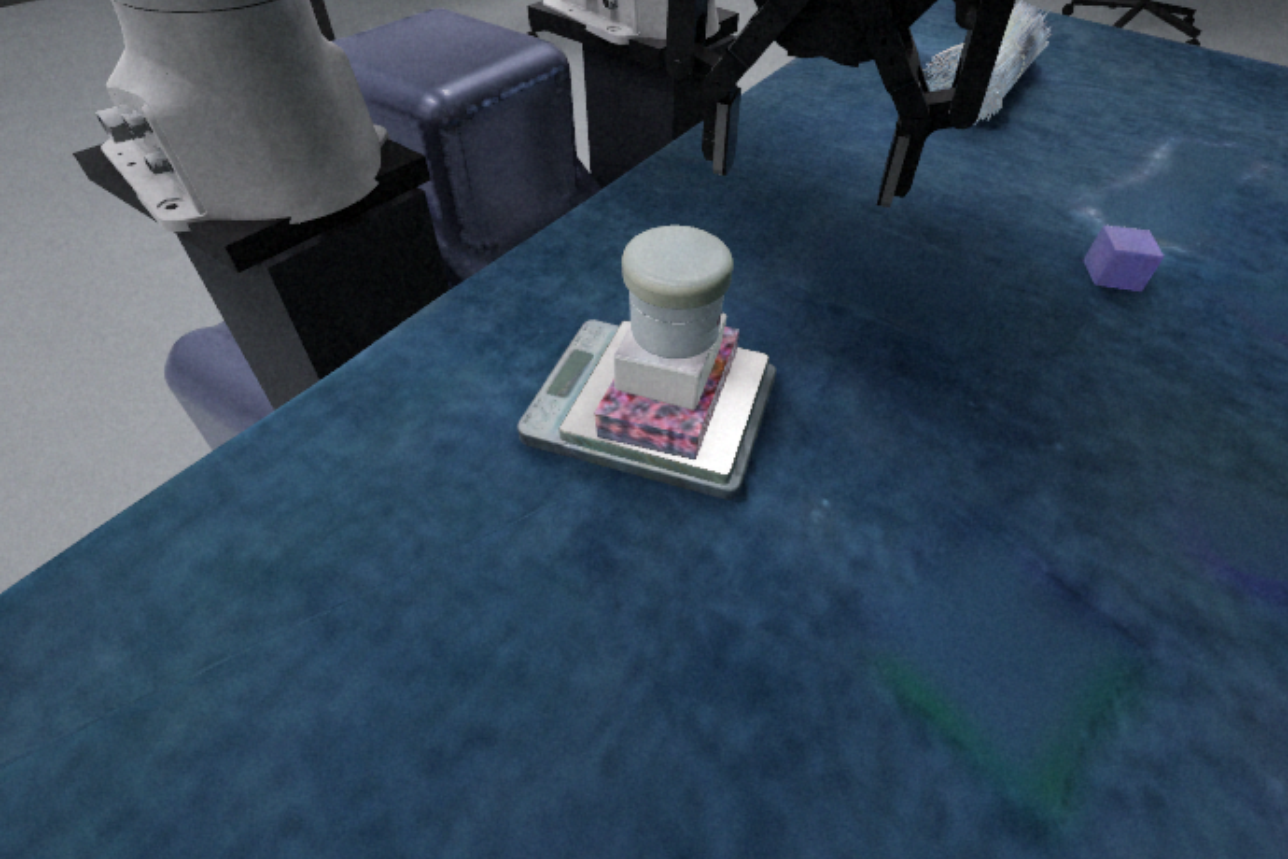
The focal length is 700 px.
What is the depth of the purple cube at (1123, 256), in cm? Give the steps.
True span ≈ 4.8 cm
Opposite edges: (1119, 289), (1128, 228)
Apparent span = √((1128 - 1119)² + (289 - 228)²) = 62 px
Depth = focal length × true span / apparent span = 700 × 4.8 / 62 = 54.2 cm
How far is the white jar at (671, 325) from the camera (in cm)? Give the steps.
True span ≈ 4.6 cm
Opposite edges: (631, 324), (720, 327)
Apparent span = √((720 - 631)² + (327 - 324)²) = 89 px
Depth = focal length × true span / apparent span = 700 × 4.6 / 89 = 36.2 cm
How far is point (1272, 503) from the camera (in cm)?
40.7
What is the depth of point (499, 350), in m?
0.453
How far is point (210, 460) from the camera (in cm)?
37.7
